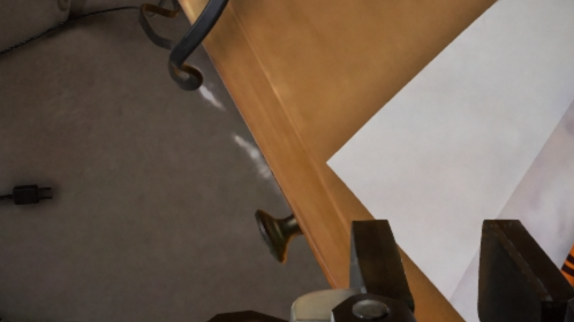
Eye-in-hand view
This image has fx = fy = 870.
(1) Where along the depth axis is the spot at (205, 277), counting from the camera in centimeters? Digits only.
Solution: 113.2
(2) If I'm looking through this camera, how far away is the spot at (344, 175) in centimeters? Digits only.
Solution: 29.9
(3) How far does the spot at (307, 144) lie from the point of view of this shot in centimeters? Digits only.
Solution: 32.2
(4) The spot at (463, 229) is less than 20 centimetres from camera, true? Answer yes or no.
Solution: no
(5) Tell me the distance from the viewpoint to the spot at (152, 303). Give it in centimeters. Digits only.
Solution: 113.3
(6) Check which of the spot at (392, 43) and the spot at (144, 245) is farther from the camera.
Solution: spot at (144, 245)
